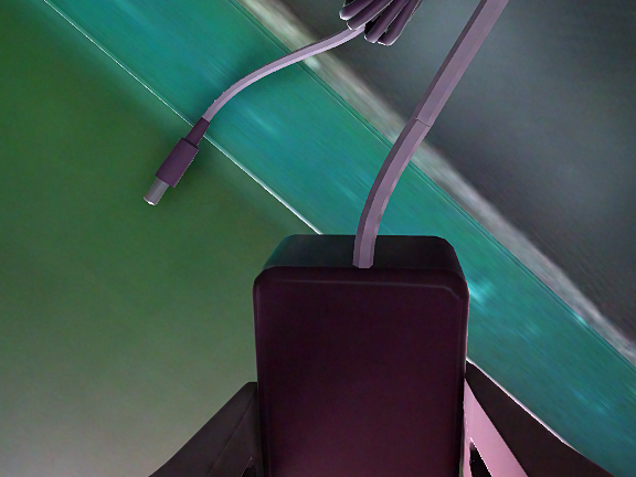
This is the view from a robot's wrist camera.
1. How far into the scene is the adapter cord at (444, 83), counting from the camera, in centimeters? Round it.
8
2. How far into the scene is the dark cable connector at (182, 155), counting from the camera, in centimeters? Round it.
21
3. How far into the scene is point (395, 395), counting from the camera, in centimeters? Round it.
10
